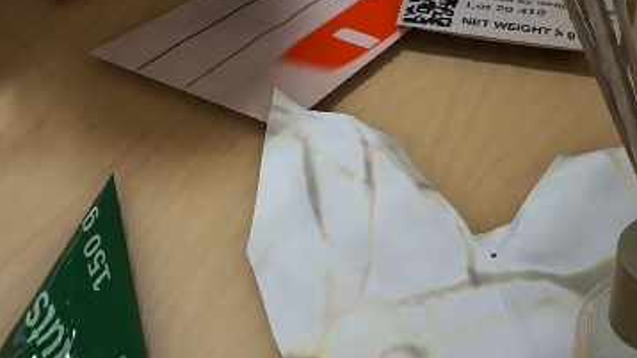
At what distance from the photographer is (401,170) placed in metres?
0.58

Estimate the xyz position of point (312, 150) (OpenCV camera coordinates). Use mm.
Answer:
(-3, -11, 607)

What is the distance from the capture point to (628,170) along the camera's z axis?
1.907 feet

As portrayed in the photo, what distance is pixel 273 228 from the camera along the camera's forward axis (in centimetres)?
57.6

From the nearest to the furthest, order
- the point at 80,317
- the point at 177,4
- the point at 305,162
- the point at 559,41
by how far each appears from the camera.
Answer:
the point at 80,317
the point at 305,162
the point at 559,41
the point at 177,4

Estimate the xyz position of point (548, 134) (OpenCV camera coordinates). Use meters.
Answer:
(0.094, -0.018, 0.622)

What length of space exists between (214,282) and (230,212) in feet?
0.12

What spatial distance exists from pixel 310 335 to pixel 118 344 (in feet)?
0.23

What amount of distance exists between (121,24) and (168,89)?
53 millimetres

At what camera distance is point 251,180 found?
610 mm

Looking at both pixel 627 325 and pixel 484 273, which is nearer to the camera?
pixel 627 325

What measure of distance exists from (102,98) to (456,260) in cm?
18.4

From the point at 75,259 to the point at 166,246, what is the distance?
0.04m

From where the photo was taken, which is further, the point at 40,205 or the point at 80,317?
the point at 40,205

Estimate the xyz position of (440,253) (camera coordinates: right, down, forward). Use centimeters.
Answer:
(4.5, 2.7, 55.7)

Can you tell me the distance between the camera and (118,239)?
57.3 cm

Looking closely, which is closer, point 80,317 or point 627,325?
point 627,325

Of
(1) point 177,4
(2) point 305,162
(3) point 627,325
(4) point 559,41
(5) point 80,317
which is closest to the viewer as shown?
(3) point 627,325

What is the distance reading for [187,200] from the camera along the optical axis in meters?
0.60

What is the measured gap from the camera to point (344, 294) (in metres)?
0.55

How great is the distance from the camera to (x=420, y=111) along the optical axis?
2.084 ft

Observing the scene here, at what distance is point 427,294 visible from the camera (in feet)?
1.79

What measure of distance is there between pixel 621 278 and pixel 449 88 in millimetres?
233
